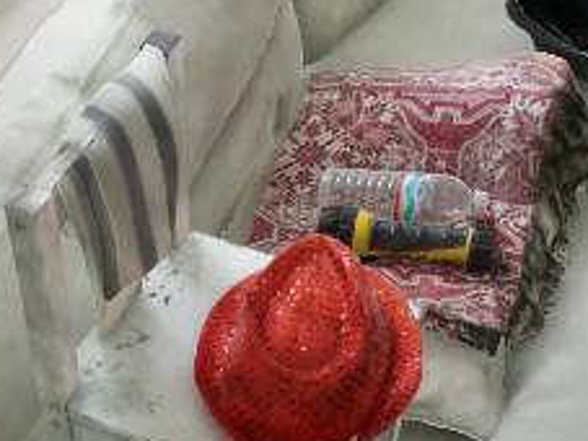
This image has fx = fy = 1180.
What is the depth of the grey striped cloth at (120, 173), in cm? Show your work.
Real size ≈ 17.4 cm
Edges: (107, 83), (137, 279)
Size in pixels = √((137 - 107)² + (279 - 83)²) = 198 px
Depth = focal length · real size / size in pixels = 1180 · 17.4 / 198 = 103.7 cm
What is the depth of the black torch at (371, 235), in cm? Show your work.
Real size ≈ 17.2 cm
Edges: (318, 225), (468, 255)
Size in pixels = √((468 - 318)² + (255 - 225)²) = 153 px
Depth = focal length · real size / size in pixels = 1180 · 17.2 / 153 = 132.7 cm
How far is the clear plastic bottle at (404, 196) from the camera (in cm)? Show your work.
Real size ≈ 17.7 cm
Edges: (318, 190), (471, 202)
Size in pixels = √((471 - 318)² + (202 - 190)²) = 153 px
Depth = focal length · real size / size in pixels = 1180 · 17.7 / 153 = 136.5 cm
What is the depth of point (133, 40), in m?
1.331
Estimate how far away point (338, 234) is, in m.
1.374
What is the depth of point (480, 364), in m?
1.315
